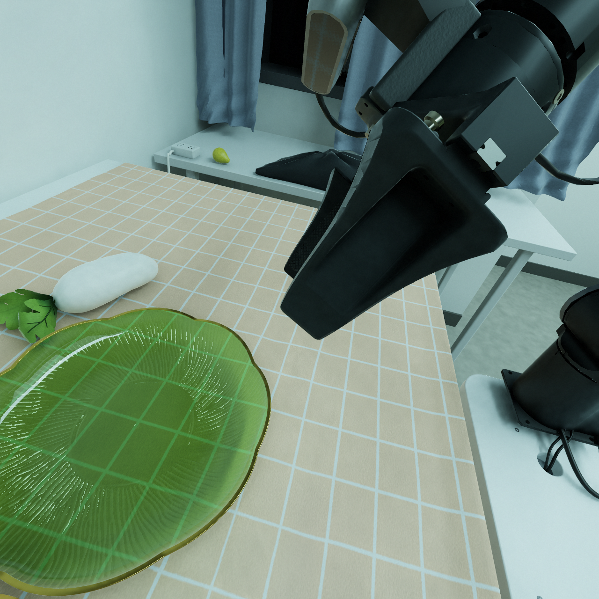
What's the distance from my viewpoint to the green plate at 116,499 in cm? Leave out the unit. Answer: 26.0
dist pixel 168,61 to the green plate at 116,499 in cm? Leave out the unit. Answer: 108.2
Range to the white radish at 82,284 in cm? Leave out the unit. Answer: 37.7
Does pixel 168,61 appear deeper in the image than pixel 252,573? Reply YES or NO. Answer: YES.
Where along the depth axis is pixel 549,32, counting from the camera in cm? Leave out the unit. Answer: 12.3
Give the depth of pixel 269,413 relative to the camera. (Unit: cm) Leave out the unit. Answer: 29.8
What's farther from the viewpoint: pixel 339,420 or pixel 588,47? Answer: pixel 339,420
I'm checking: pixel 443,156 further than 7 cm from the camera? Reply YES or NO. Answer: YES.
